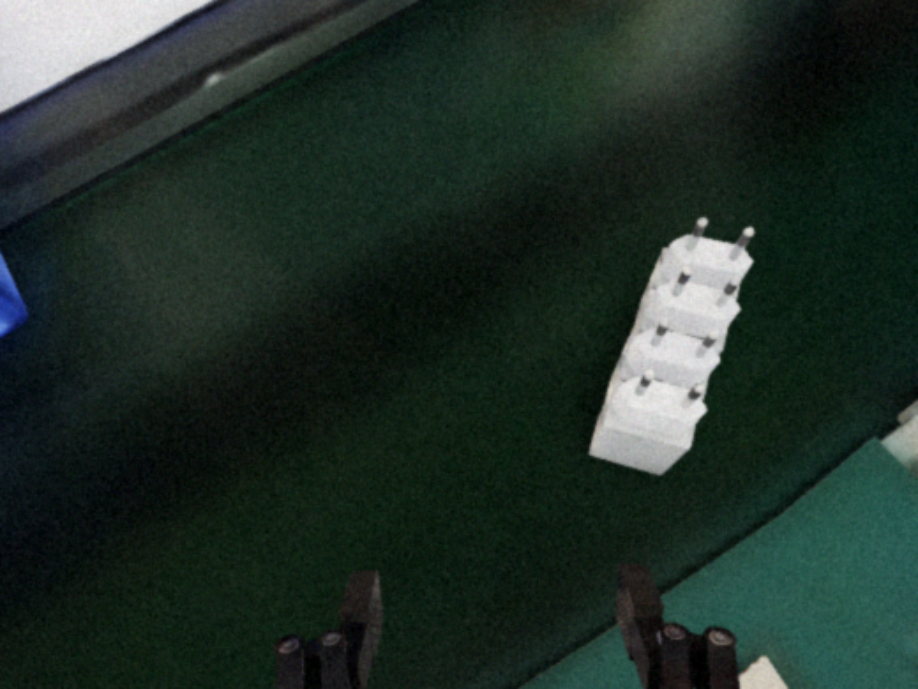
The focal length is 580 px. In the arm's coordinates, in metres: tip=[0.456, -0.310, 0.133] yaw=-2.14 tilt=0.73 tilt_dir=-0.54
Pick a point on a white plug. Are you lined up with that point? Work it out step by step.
White plug: at (631, 428)
Where the gripper would land if lowered vertically: (501, 604)
Error right in the picture ≈ 0.058 m
Error up in the picture ≈ 0.068 m
Picture right, in the arm's axes = (cos(yaw), sin(yaw)) = (cos(-2.14), sin(-2.14)) = (-0.539, -0.842)
Picture up, in the arm's axes = (-sin(yaw), cos(yaw)) = (0.842, -0.539)
Move = error right × picture right + error up × picture up = 0.058 × (-0.539, -0.842) + 0.068 × (0.842, -0.539) = (0.026, -0.085) m
Goal = tip + move = (0.456, -0.310) + (0.026, -0.085) = (0.482, -0.395) m
Length of the move = √(0.026² + (-0.085)²) = 0.089 m
Lined up (within 0.02 m)? 0.089 ≥ 0.02, so no
